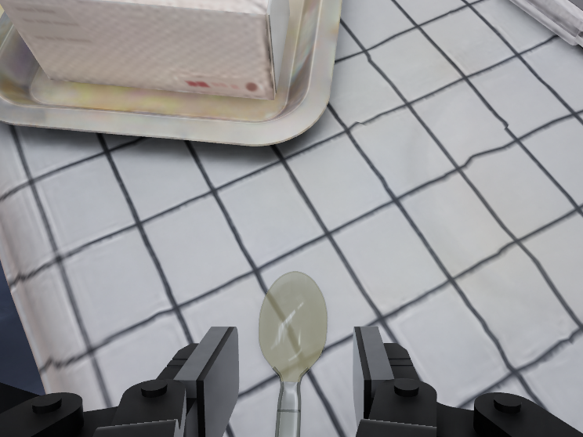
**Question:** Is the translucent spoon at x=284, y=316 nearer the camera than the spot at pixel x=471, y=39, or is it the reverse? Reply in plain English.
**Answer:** The translucent spoon at x=284, y=316 is in front.

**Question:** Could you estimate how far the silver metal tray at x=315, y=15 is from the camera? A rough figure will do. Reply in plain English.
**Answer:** It's 12 inches away.

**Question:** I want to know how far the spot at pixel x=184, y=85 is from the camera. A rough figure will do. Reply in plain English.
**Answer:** About 11 inches.

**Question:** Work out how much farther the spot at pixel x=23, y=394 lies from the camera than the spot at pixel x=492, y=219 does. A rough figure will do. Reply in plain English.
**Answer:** 8 inches behind.

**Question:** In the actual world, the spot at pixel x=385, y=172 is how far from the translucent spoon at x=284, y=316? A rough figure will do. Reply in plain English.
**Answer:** 4 inches or so.

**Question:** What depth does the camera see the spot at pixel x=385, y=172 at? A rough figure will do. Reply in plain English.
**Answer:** Roughly 10 inches from the viewpoint.

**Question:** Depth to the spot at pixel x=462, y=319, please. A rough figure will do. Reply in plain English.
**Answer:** Around 9 inches.

